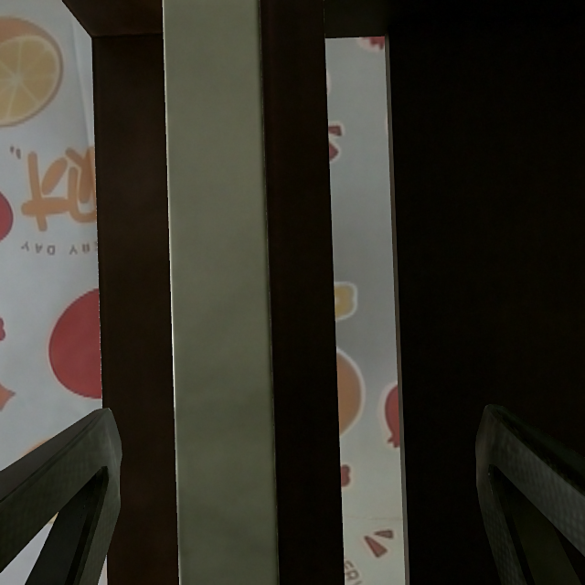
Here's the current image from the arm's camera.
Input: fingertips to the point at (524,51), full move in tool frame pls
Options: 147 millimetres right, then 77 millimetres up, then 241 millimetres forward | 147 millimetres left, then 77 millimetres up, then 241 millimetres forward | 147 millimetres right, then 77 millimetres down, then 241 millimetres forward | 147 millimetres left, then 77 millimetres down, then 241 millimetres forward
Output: 147 millimetres right, then 77 millimetres up, then 241 millimetres forward
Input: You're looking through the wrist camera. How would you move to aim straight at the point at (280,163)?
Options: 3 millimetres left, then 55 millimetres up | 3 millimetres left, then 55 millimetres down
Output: 3 millimetres left, then 55 millimetres up
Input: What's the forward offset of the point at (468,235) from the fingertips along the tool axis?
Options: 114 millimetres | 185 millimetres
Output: 185 millimetres
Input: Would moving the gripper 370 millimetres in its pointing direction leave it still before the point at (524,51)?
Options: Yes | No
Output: No
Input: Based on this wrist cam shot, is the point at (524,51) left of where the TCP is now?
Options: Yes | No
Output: No
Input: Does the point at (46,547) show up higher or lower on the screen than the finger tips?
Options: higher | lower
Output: lower
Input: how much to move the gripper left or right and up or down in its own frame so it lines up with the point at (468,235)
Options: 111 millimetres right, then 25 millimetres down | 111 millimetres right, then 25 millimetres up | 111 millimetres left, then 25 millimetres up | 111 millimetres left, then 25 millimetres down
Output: 111 millimetres right, then 25 millimetres down
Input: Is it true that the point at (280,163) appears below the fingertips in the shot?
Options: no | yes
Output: no
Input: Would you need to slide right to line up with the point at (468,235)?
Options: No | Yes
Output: Yes
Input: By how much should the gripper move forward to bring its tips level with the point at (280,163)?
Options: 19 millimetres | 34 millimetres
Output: 19 millimetres
